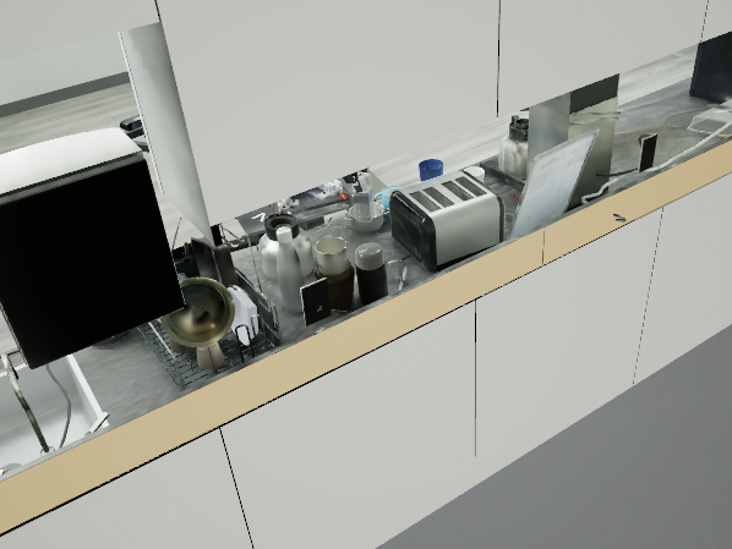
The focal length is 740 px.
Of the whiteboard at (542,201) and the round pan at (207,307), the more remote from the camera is the whiteboard.
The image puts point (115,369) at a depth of 1.99m.
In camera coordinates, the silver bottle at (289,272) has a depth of 2.05m.
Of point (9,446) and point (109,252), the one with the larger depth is point (9,446).
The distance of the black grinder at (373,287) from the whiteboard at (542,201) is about 0.61m.
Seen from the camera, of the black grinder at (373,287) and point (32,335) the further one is the black grinder at (373,287).
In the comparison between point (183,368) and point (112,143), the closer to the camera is point (112,143).
